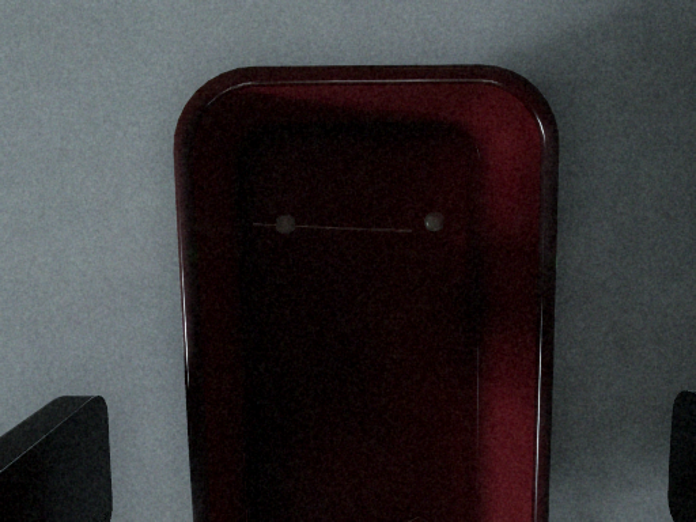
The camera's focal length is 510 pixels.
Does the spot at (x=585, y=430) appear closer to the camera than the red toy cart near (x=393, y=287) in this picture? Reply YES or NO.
NO.
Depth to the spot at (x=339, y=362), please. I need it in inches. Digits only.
3.4
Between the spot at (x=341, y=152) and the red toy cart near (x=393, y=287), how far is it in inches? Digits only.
0.9
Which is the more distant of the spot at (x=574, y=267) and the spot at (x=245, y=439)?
spot at (x=574, y=267)
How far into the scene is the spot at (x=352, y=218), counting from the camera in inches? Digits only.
3.3
